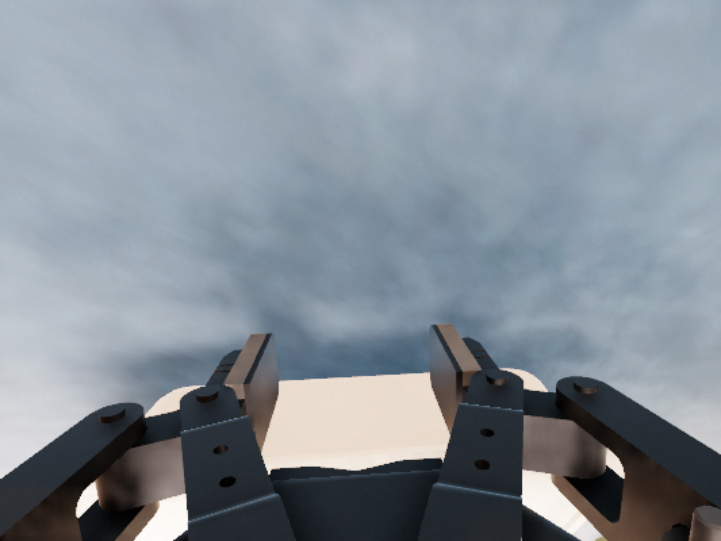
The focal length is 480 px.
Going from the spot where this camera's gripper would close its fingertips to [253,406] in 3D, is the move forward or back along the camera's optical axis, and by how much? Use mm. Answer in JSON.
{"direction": "back", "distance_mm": 32}

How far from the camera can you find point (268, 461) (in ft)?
0.445

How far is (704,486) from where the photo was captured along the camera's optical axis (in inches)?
2.90

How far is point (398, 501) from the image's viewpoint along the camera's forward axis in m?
0.076

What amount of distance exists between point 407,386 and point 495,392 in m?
0.077

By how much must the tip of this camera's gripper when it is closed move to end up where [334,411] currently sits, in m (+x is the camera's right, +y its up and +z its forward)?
(-0.007, -0.021, 0.016)

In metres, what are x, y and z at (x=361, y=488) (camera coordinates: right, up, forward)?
(0.000, -0.036, 0.079)

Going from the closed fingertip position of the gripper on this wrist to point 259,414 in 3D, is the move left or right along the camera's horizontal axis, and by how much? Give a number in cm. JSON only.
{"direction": "left", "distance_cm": 2.4}

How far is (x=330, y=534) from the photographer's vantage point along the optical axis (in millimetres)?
70

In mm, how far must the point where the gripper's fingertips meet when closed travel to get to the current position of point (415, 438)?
33

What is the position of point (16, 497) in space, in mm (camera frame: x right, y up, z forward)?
(-56, -37, 80)

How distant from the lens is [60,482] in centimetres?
8.3

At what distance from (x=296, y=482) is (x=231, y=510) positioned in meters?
0.019

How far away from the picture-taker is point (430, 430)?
0.517 ft

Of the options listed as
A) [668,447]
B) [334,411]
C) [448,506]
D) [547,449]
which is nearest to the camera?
[448,506]

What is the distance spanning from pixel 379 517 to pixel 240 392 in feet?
0.184

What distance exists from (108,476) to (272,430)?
6.6 cm

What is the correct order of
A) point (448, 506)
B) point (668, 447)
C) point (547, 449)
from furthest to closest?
point (547, 449), point (668, 447), point (448, 506)

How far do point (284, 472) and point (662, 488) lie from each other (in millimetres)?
65

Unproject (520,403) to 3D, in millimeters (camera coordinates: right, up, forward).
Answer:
(34, -29, 100)

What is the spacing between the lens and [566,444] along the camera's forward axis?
0.104 meters

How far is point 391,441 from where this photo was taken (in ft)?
0.506

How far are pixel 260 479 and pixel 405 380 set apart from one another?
4.50 inches

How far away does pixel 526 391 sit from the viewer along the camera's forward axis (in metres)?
0.115

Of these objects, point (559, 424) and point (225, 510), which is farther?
point (559, 424)

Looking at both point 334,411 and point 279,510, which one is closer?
point 279,510

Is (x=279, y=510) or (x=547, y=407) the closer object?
(x=279, y=510)
